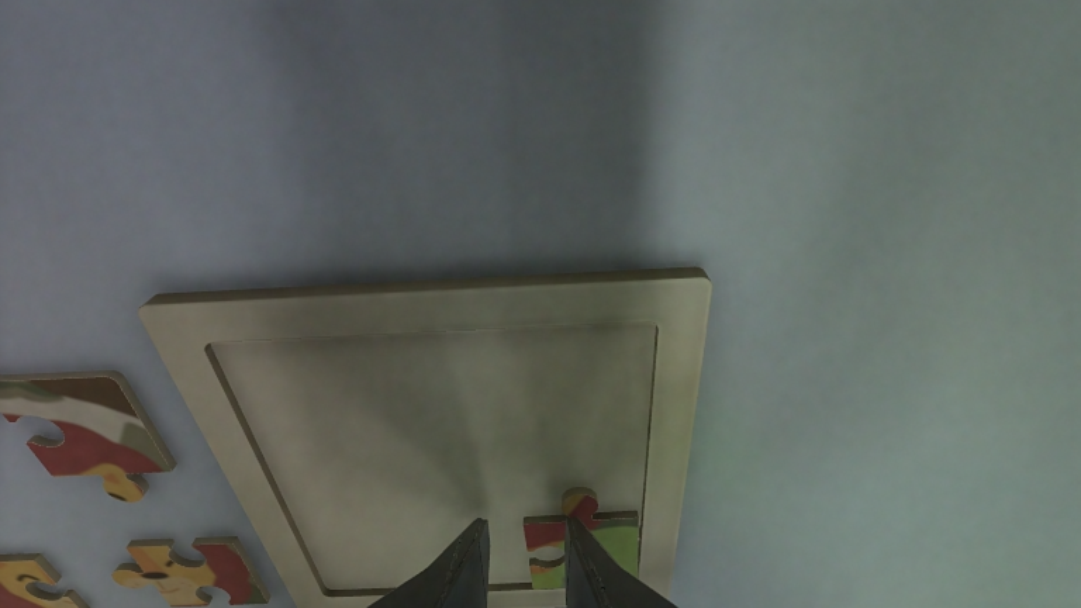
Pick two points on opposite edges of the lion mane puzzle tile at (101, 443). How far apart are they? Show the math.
Real size ~ 3.9 cm
Opposite edges: (45, 373), (144, 496)
Apparent size = sqrt((144 - 45)**2 + (496 - 373)**2) = 158 px
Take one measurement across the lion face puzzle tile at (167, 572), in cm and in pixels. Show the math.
Real size ~ 4.1 cm
Opposite edges: (111, 574), (256, 569)
Apparent size = sqrt((256 - 111)**2 + (574 - 569)**2) = 145 px
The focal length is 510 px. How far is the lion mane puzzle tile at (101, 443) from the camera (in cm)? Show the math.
Depth = focal length * real size / apparent size = 510 * 3.9 / 158 = 12.6 cm
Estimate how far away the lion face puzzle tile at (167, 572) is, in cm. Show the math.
Depth = focal length * real size / apparent size = 510 * 4.1 / 145 = 14.4 cm
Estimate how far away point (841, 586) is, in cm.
15.7
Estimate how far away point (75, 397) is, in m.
0.11
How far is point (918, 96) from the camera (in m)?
0.08
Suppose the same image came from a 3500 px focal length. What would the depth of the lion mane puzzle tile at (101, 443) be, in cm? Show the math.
Depth = focal length * real size / apparent size = 3500 * 3.9 / 158 = 86.4 cm
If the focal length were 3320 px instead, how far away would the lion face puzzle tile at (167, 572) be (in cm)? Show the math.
Depth = focal length * real size / apparent size = 3320 * 4.1 / 145 = 93.9 cm
